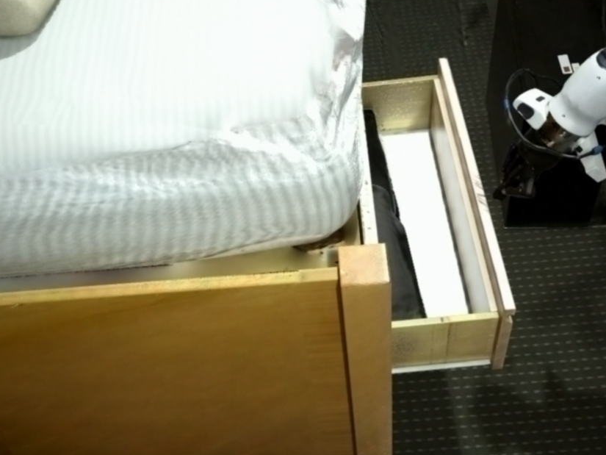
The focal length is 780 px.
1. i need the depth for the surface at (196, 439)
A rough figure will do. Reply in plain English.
The distance from the camera to the surface at (196, 439) comes out to 1.4m.
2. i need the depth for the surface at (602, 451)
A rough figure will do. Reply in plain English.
The distance from the camera to the surface at (602, 451) comes out to 1.8m.
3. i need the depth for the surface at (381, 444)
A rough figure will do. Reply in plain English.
The distance from the camera to the surface at (381, 444) comes out to 1.3m.
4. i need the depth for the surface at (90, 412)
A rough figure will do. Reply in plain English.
The distance from the camera to the surface at (90, 412) comes out to 1.3m.
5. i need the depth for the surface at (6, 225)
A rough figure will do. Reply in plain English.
The distance from the camera to the surface at (6, 225) comes out to 1.0m.
